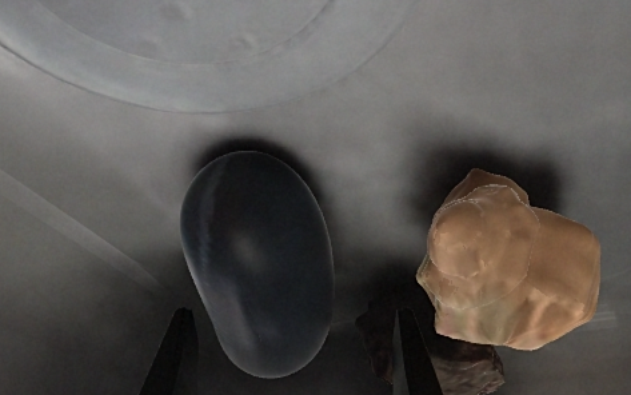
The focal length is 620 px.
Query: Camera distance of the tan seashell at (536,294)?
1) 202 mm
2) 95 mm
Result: 2
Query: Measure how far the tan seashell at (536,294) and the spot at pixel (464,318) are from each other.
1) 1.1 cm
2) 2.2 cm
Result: 1
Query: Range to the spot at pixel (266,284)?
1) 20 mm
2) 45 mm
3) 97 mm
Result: 3
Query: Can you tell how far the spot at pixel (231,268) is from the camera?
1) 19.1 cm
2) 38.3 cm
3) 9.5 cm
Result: 3
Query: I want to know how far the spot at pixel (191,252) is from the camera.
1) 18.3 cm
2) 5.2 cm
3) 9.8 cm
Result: 3
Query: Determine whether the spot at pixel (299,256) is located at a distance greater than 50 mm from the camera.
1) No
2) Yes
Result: 2
